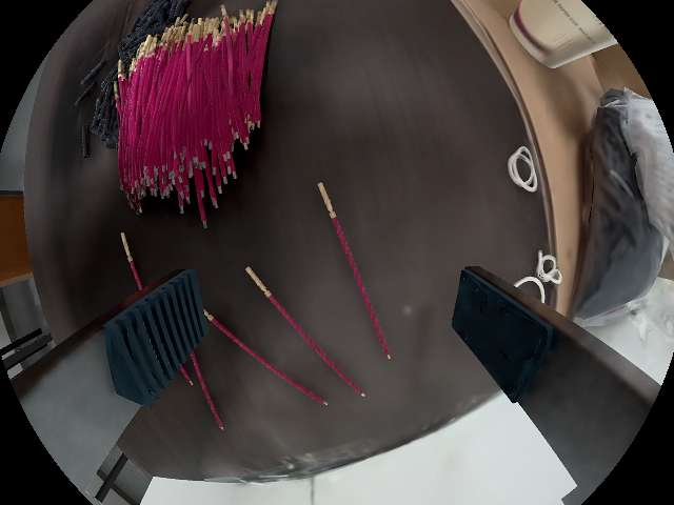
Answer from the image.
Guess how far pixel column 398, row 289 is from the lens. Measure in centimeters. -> 11.1 cm
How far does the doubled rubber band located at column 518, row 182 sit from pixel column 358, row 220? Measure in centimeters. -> 9.9 cm
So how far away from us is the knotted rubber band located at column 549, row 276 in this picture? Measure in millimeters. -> 115 mm
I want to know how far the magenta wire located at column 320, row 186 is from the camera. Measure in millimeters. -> 99 mm
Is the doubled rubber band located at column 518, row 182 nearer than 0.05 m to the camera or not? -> No
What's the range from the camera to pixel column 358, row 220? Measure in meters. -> 0.105 m
